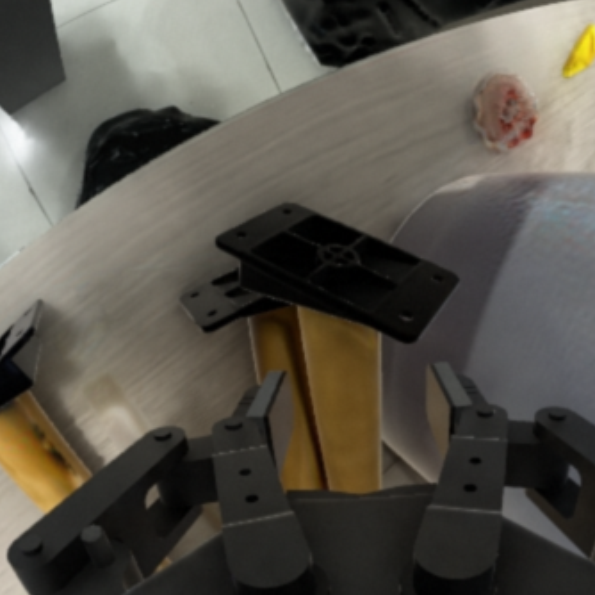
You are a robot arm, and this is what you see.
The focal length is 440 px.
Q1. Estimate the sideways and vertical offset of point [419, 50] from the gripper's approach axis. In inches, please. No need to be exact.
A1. Right by 2 inches, up by 6 inches

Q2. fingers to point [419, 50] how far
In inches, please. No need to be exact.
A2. 8 inches

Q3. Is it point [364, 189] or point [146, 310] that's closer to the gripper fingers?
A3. Point [146, 310]

